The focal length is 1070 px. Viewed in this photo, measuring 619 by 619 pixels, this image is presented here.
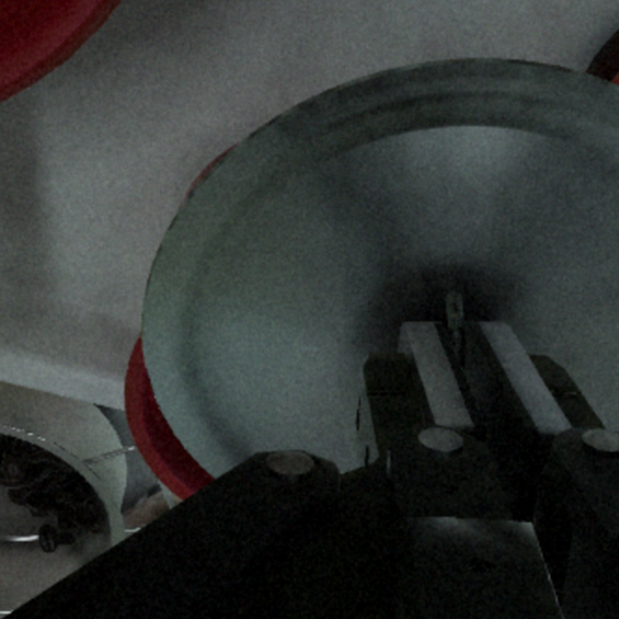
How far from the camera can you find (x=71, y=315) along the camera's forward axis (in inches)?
13.13

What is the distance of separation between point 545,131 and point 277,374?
5.7 centimetres

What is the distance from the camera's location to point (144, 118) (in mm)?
302

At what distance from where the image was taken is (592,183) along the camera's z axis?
162 mm

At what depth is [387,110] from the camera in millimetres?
152

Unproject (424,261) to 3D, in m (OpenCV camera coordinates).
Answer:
(0.017, -0.007, 0.164)

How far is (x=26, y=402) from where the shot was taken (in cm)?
34.0

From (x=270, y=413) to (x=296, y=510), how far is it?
7.2 centimetres

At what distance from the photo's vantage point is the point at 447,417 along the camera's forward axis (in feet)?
0.449

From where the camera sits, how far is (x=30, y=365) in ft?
1.051

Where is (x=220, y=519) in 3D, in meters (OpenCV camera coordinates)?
(-0.009, 0.022, 0.111)

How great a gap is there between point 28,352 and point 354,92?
0.199 m

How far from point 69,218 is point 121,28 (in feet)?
0.203

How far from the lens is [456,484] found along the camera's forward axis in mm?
119

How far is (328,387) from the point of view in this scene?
0.585 ft

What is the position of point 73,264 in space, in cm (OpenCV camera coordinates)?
(-7.4, -1.4, 32.9)
